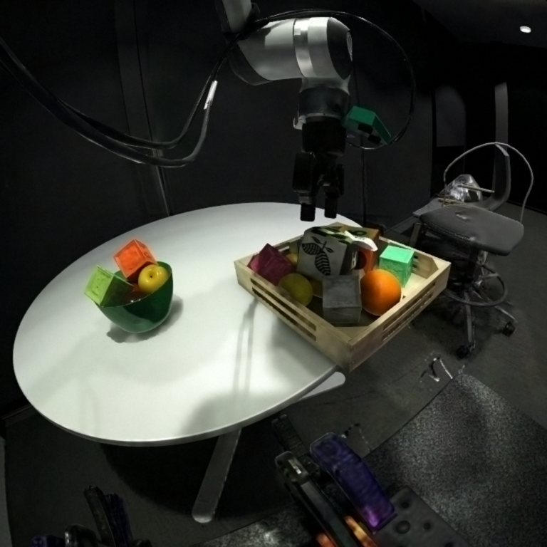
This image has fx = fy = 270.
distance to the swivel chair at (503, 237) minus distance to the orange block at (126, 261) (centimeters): 44.5
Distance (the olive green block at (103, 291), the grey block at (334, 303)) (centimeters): 35.0
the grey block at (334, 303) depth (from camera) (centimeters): 37.2
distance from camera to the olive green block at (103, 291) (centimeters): 37.1
